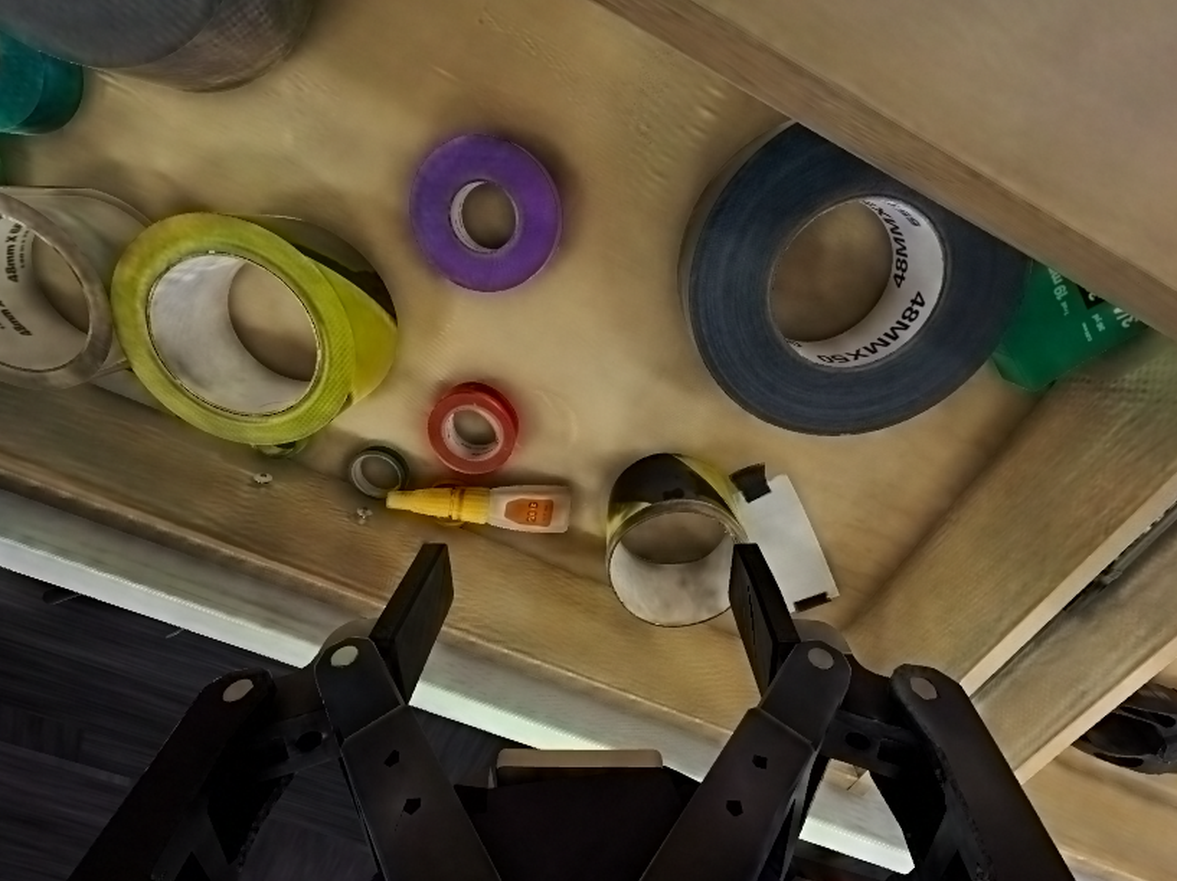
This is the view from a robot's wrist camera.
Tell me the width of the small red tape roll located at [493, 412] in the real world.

51mm.

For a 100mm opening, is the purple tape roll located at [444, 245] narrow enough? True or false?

True.

